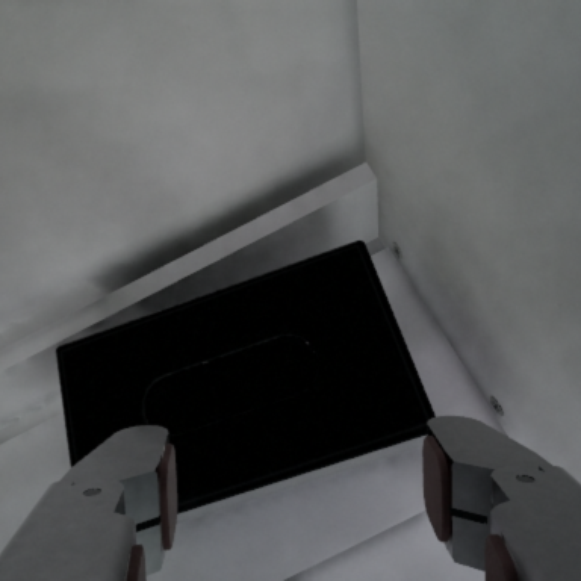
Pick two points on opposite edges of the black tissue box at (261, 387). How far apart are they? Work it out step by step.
Physical span ≈ 20.6 cm
Opposite edges: (69, 456), (403, 338)
Span in the image = √((403 - 69)² + (456 - 338)²) = 354 px
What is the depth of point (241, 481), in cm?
29.2
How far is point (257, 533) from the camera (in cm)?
37.2
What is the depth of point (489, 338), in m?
0.302
